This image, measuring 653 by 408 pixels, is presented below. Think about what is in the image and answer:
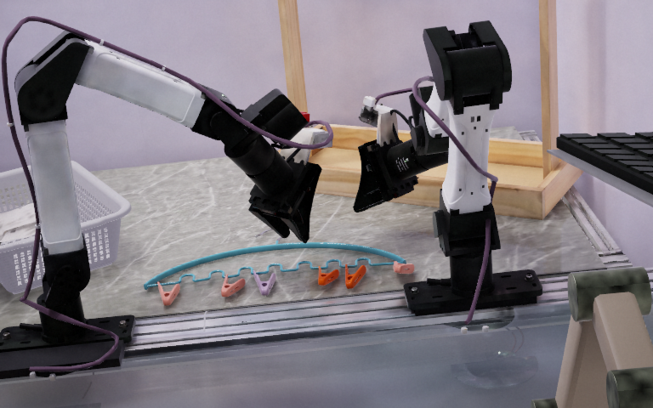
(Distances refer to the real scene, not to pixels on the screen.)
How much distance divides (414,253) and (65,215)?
1.914 feet

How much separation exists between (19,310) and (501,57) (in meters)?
0.868

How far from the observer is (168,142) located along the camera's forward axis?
7.795ft

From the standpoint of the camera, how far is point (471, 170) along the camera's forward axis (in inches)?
61.72

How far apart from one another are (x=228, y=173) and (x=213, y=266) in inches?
17.41

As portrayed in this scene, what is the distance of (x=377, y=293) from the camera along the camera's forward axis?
5.730ft

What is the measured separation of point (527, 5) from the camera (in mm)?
2321

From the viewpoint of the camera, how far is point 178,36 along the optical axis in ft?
7.551

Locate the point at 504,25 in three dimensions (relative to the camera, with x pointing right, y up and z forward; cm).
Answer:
(36.8, 36.8, 233.3)

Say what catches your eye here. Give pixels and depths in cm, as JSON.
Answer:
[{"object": "keyboard", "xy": [633, 149], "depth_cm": 127.8}, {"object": "blue hanger", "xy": [325, 278], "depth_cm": 175.4}]

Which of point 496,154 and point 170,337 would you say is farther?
point 496,154

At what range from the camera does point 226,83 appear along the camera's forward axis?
2341 millimetres

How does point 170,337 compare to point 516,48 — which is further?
point 516,48

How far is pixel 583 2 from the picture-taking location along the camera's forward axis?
2.009 meters

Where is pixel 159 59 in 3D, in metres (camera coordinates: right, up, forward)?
(-0.342, 0.297, 2.315)

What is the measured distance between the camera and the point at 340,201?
6.891ft

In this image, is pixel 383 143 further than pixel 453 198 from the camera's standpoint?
Yes

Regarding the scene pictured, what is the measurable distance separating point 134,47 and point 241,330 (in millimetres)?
852
